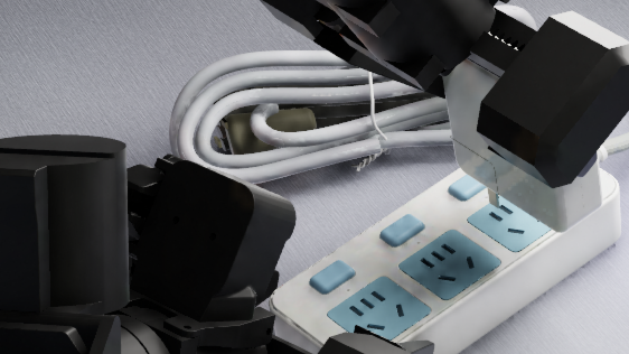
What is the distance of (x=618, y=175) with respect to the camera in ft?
3.667

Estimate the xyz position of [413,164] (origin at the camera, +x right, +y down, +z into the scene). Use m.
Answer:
(0.049, -0.006, 1.146)

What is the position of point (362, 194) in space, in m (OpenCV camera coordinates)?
(0.023, 0.009, 1.134)

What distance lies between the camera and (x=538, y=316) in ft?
3.450

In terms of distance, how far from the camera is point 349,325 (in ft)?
3.343

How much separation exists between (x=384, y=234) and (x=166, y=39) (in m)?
0.247

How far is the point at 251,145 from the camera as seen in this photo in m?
1.147

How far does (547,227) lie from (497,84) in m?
0.162

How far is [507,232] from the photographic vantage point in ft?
3.447

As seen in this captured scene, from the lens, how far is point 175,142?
1145 mm

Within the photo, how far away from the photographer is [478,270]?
1.034 metres

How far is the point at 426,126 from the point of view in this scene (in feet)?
3.800

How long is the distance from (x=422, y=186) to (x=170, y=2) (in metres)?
0.222

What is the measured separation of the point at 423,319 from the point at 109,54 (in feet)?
1.021

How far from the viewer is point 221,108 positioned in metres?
1.137

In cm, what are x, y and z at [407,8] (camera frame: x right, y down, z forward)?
(3.6, -6.5, 89.6)

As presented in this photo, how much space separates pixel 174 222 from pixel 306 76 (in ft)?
0.754
